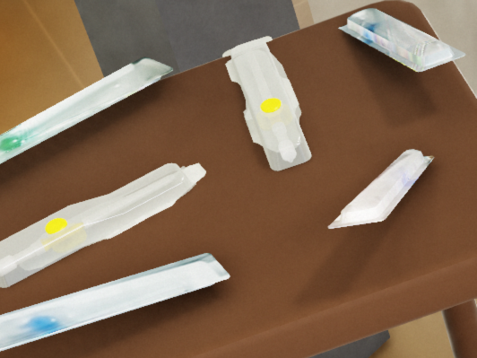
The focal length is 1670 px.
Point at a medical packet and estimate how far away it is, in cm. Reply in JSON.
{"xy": [364, 26], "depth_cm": 94.4}
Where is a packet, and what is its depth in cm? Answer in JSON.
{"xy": [89, 98], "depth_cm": 96.1}
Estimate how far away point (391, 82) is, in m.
0.92
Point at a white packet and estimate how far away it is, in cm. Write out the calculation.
Position in the image: (264, 91)
Edges: (243, 113), (295, 95)
Span in the image = √((295 − 243)² + (113 − 95)²) = 55 px
True span ≈ 3.1 cm
Depth = focal length × true span / span in the image = 1670 × 3.1 / 55 = 94.1 cm
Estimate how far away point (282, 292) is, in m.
0.82
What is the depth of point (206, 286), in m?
0.82
